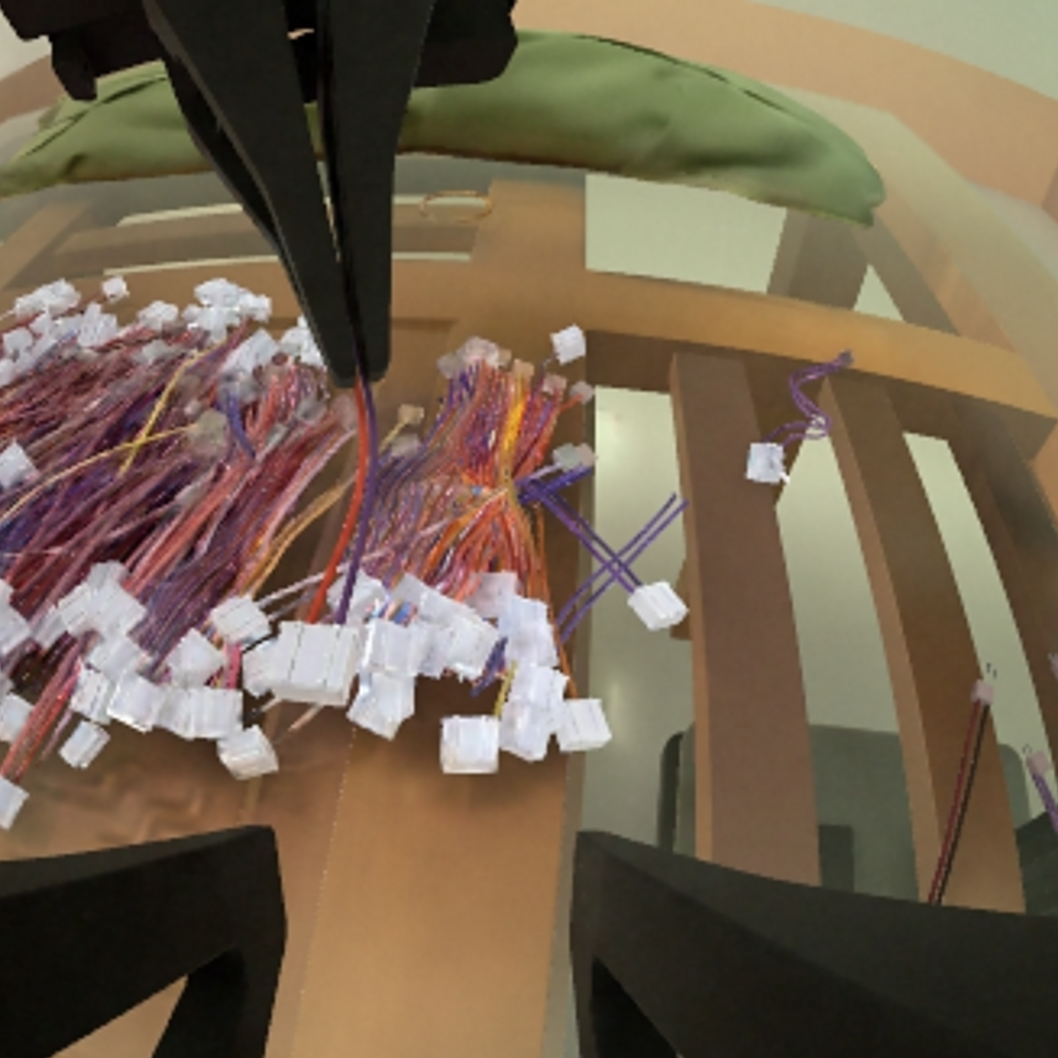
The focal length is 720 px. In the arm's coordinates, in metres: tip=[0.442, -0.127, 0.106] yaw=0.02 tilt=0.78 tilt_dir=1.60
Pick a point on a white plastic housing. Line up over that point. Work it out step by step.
White plastic housing: pixel (328, 681)
Going straight down, the gripper lands at: (449, 953)
Offset right in the image ≈ -0.012 m
Offset up in the image ≈ 0.022 m
Image right, in the arm's axes = (cos(yaw), sin(yaw)) = (cos(0.02), sin(0.02)) = (1.000, 0.020)
Image up, in the arm's axes = (-sin(yaw), cos(yaw)) = (-0.020, 1.000)
Move = offset right · image right + offset up · image up = -0.012 · (1.000, 0.020) + 0.022 · (-0.020, 1.000) = (-0.012, 0.022) m
Target = tip + move = (0.442, -0.127) + (-0.012, 0.022) = (0.430, -0.105) m
Length of the move = √((-0.012)² + 0.022²) = 0.025 m
Already lined up (within 0.02 m)? 0.025 ≥ 0.02, so no
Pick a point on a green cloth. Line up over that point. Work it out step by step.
Green cloth: pixel (697, 108)
Going straight down, the gripper lands at: (449, 953)
Offset right in the image ≈ 0.109 m
Offset up in the image ≈ 0.339 m
Image right, in the arm's axes = (cos(yaw), sin(yaw)) = (cos(0.02), sin(0.02)) = (1.000, 0.020)
Image up, in the arm's axes = (-sin(yaw), cos(yaw)) = (-0.020, 1.000)
Move = offset right · image right + offset up · image up = 0.109 · (1.000, 0.020) + 0.339 · (-0.020, 1.000) = (0.102, 0.341) m
Target = tip + move = (0.442, -0.127) + (0.102, 0.341) = (0.544, 0.214) m
Length of the move = √(0.102² + 0.341²) = 0.356 m
Already lined up (within 0.02 m)? 0.356 ≥ 0.02, so no
